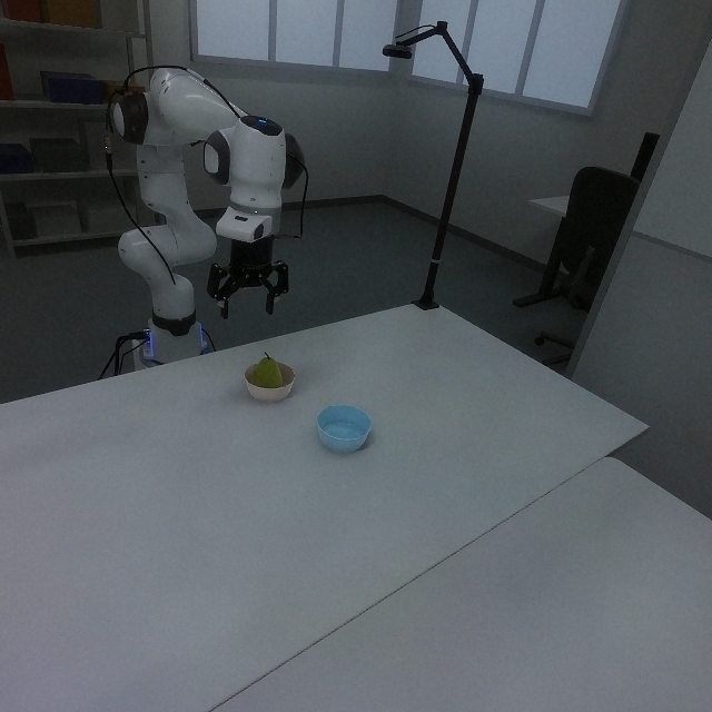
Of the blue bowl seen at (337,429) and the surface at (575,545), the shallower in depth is the surface at (575,545).
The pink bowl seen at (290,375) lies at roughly 1291 mm from the camera.
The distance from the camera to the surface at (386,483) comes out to 1060 mm.
